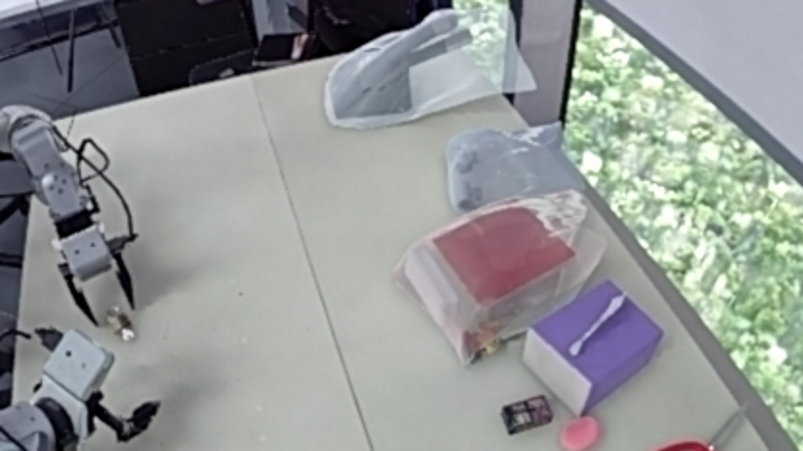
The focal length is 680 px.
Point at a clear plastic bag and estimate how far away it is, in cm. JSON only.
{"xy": [522, 243], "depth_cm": 73.7}
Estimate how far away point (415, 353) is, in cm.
75.0
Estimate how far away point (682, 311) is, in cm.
140.3
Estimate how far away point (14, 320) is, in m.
0.980
